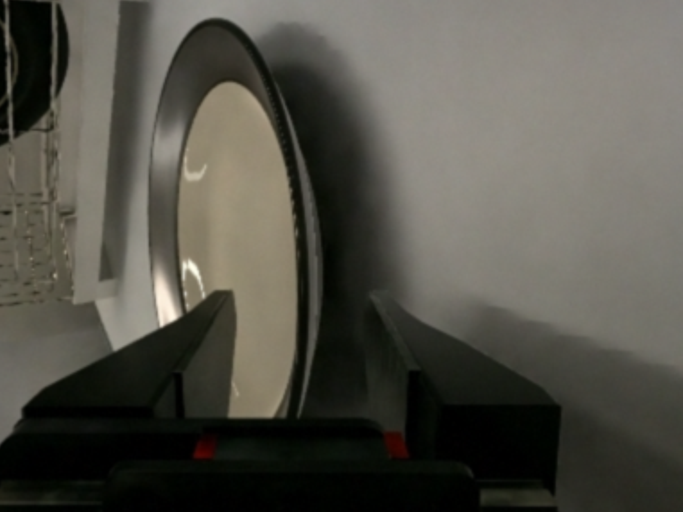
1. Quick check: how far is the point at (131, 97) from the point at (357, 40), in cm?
~42.3 cm
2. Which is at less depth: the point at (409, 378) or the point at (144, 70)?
The point at (409, 378)
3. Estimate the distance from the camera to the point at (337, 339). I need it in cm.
~24.9 cm
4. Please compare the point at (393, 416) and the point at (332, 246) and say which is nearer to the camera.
The point at (393, 416)
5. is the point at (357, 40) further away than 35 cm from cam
No
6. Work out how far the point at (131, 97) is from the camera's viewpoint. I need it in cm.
~57.7 cm
